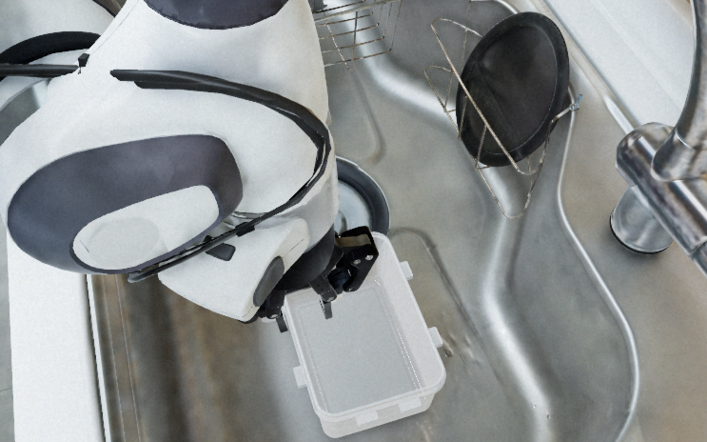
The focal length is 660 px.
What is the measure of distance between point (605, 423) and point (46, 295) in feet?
1.467

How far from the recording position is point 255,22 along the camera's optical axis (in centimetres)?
28.0

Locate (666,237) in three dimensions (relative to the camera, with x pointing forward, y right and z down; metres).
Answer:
(0.522, 0.242, 0.013)

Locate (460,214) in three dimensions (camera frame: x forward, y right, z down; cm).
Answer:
(79.1, 12.6, -0.7)

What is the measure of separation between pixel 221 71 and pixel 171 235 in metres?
0.087

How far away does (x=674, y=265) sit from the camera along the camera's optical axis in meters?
0.541

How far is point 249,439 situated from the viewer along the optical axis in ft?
2.080

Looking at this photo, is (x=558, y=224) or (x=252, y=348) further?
(x=252, y=348)

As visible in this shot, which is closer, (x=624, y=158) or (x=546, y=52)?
(x=624, y=158)

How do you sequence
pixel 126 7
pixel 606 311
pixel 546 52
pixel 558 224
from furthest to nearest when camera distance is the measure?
pixel 546 52 > pixel 558 224 > pixel 606 311 > pixel 126 7

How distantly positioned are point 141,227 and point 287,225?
0.322ft

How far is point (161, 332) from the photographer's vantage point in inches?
25.27

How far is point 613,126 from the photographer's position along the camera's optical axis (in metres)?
0.621

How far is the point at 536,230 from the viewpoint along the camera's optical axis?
25.27 inches

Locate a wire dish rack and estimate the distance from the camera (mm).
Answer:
(353, 10), 714 mm

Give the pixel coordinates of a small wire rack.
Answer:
(452,67)

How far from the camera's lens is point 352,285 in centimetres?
54.4

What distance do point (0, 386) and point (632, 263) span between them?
1279 mm

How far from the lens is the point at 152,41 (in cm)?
27.8
